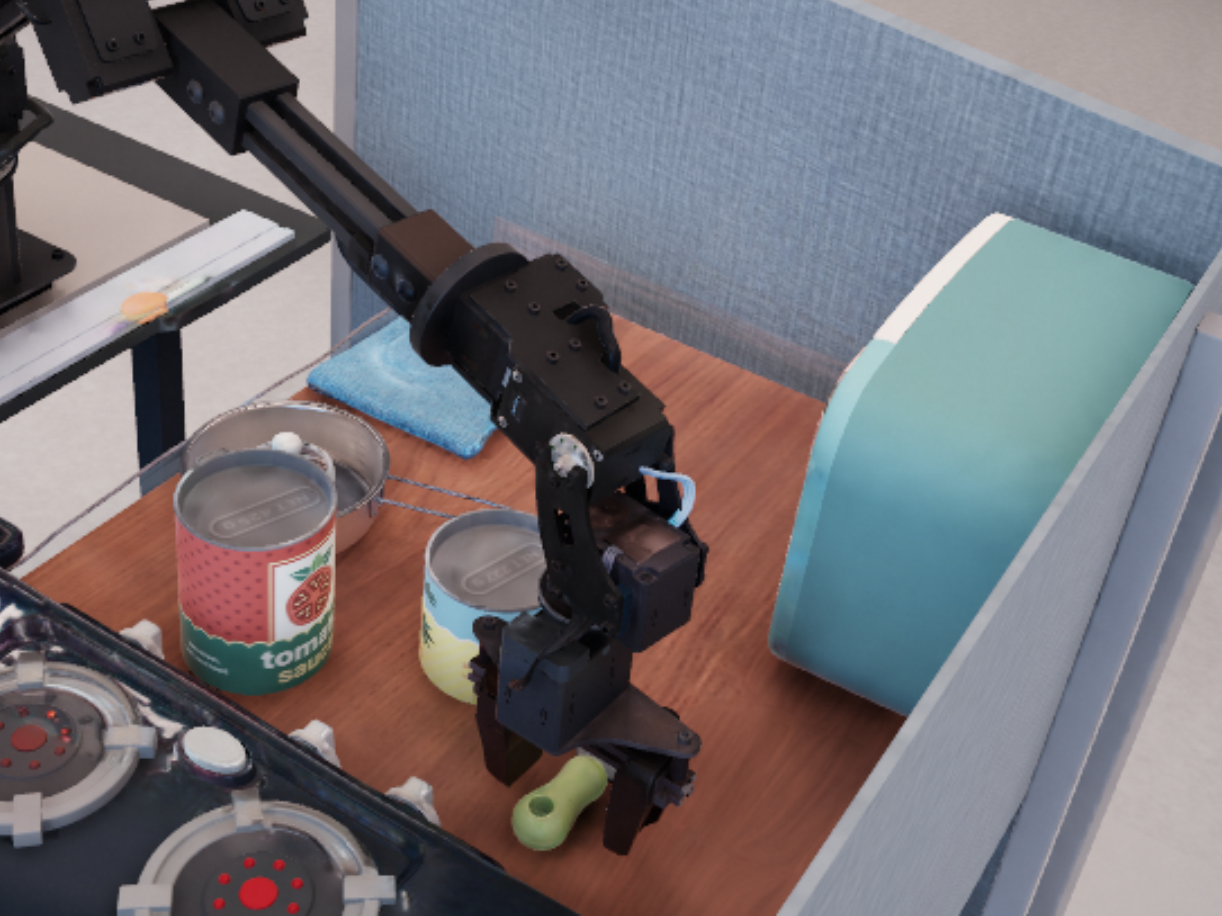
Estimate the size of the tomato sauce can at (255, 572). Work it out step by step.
True span ≈ 10.3 cm
Opposite edges: (255, 447), (255, 694)
Span in pixels = 694 - 447 = 247 px
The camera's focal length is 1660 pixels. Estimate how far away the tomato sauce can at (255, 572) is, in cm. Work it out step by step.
Distance = focal length × true span / span in pixels = 1660 × 10.3 / 247 = 69.2 cm
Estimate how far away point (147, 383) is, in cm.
113.4
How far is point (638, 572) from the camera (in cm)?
54.8
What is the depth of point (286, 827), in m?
0.587
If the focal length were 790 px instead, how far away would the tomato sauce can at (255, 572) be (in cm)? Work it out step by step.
Distance = focal length × true span / span in pixels = 790 × 10.3 / 247 = 32.9 cm
